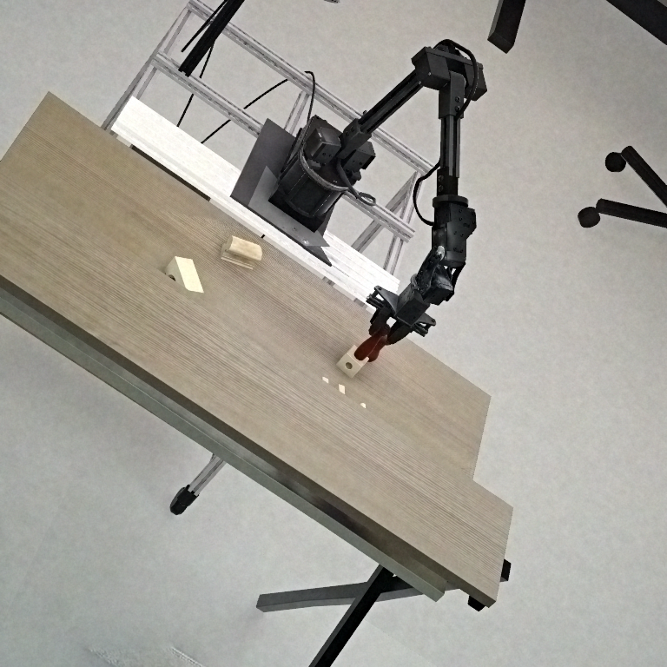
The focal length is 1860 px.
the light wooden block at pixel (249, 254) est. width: 0.04 m
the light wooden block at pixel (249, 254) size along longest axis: 0.06 m
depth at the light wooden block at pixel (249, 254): 2.65 m
